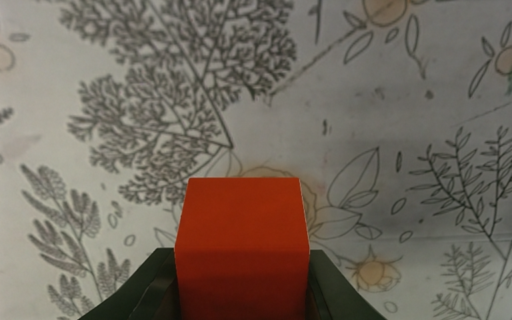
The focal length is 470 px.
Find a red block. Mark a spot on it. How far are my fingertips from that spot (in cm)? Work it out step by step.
Where the fingertips would meet: pixel (244, 302), depth ≈ 11.6 cm
Red block: pixel (237, 247), depth ≈ 8.7 cm
Forward = object depth - fingertip depth = 8.7 - 11.6 = -2.9 cm
Right of the fingertips ≈ -0.1 cm
Down from the fingertips ≈ -1.9 cm
Distance = sqrt(forward^2 + right^2 + down^2) = sqrt((-2.9)^2 + (-0.1)^2 + (-1.9)^2) = 3.5 cm
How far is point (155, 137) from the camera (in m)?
0.142
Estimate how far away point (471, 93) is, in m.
0.140
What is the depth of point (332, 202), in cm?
16.1
